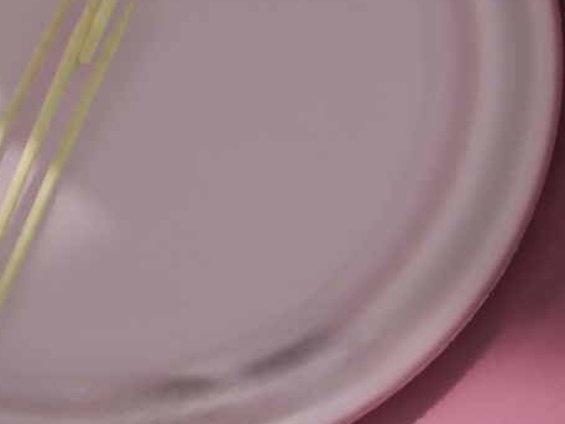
### Camera distance of pixel 150,178, in centimetres?
I'd estimate 42.6 cm.

### how far away is pixel 221,309 from the camera in this shot
(Unit: centimetres)
41.8 cm from the camera.

### depth of pixel 89,120
(Unit: centimetres)
I'd say 42.9 cm.

### What's the distance to pixel 72,108 from the camera position, in centimetres?
43.0 cm from the camera.

### I'd like the distance from the camera to pixel 408,193. (Unit: centimetres)
The camera is 42.8 cm from pixel 408,193.

### Find the distance between pixel 534,187 and the camera. (Unit: centimetres)
Roughly 42.4 cm from the viewpoint.

